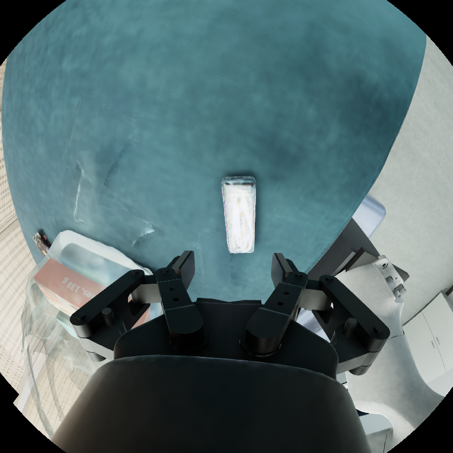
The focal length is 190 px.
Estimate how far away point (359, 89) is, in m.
0.140
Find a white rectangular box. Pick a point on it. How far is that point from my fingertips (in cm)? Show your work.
Where the fingertips would meet: at (233, 263), depth ≈ 15.3 cm
White rectangular box: at (240, 210), depth ≈ 22.0 cm
Forward = object depth − fingertip depth = 22.0 − 15.3 = 6.7 cm
Right of the fingertips ≈ 1.1 cm
Down from the fingertips ≈ -4.9 cm
Distance = √(forward² + right² + down²) = √(6.7² + 1.1² + (-4.9)²) = 8.4 cm
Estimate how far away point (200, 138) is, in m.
0.197
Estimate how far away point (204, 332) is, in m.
0.063
